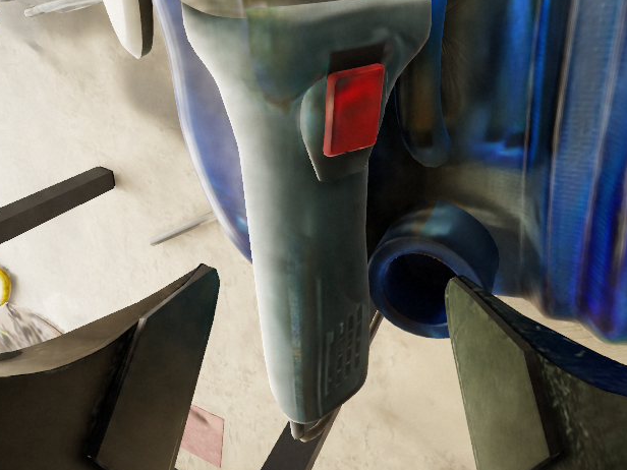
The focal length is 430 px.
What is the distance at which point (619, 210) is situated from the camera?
14.9 cm

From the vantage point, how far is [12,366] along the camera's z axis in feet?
0.238

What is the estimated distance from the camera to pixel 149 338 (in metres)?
0.100

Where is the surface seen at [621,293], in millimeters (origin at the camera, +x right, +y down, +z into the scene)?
(115, 22, 159)

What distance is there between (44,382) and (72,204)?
941 mm

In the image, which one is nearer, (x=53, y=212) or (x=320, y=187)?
(x=320, y=187)

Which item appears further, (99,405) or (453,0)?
(453,0)

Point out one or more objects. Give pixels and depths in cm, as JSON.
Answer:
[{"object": "grey green angle grinder", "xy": [260, 9], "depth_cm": 10.6}]

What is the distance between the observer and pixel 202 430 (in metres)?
1.370

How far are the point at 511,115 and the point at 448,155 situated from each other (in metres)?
0.033

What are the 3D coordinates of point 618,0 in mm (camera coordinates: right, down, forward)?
(99, -76, 134)

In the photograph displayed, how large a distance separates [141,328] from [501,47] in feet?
0.566

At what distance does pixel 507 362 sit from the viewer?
99 millimetres

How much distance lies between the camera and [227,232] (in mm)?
241

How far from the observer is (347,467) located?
1.127m

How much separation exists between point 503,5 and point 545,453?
0.164 m

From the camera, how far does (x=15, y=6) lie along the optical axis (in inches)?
33.35
